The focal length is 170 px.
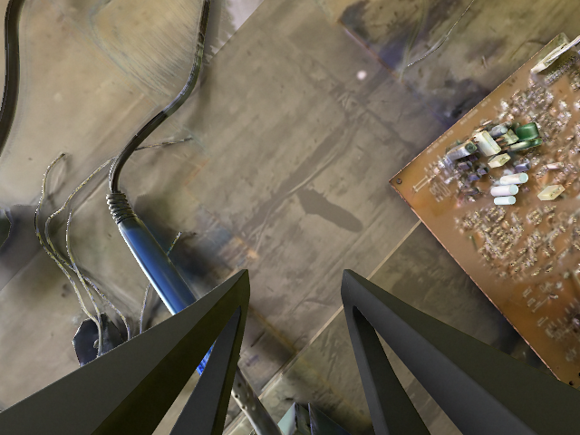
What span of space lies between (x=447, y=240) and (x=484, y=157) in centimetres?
6.4

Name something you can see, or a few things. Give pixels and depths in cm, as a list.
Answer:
- power cord [13,87]: 11.0 cm
- blue soldering iron [133,236]: 11.4 cm

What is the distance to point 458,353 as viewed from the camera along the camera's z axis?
0.029 m

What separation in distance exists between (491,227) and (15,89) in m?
0.332

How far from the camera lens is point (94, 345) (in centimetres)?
11.3

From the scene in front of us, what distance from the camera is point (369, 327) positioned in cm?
6.3

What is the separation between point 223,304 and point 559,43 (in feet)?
0.876

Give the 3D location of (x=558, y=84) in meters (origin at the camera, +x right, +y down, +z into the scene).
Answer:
(0.190, -0.094, 0.121)

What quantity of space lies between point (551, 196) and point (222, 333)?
0.215 meters

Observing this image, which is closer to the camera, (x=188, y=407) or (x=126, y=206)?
(x=188, y=407)

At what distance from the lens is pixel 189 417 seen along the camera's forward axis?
0.047 metres

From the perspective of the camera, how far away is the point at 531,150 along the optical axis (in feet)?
0.396

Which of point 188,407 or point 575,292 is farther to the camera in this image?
point 575,292

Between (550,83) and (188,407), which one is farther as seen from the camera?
(550,83)

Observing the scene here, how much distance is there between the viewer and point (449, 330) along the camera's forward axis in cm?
3.5

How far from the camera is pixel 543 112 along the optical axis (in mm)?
121

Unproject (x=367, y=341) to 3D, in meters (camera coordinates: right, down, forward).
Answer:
(0.027, 0.043, 0.060)

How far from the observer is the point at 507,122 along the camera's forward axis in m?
0.113
